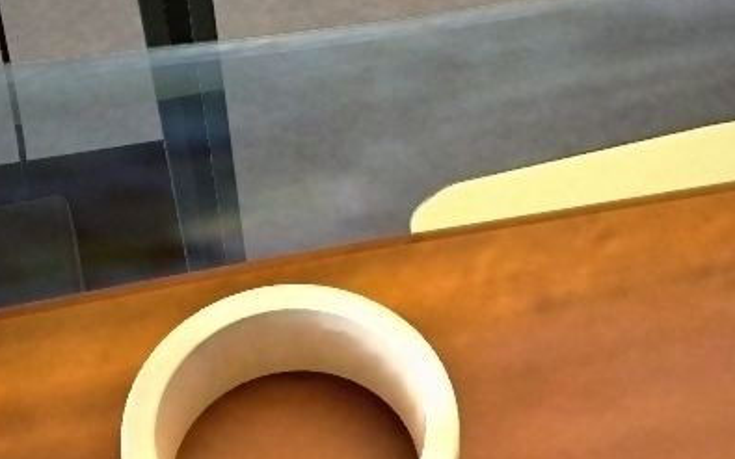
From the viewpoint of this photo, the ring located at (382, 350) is 17.8 cm away.
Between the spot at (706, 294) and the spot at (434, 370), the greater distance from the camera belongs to the spot at (706, 294).
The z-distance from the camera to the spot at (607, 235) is 20.5 cm.
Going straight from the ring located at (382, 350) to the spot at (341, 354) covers 0.9 cm.
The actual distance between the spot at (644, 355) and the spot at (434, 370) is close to 3.7 cm.
